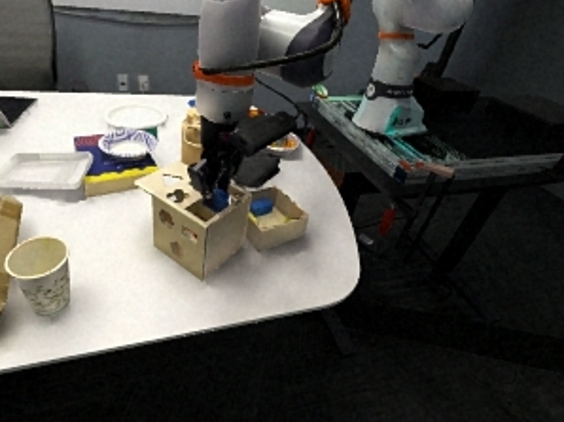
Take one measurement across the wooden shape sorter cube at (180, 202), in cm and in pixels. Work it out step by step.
Physical size ≈ 25.2 cm
Edge pixels: (144, 176), (240, 247)
Size in the image = √((240 - 144)² + (247 - 176)²) = 119 px
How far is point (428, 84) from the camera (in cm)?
120.4
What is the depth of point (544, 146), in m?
1.111
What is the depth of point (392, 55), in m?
0.901
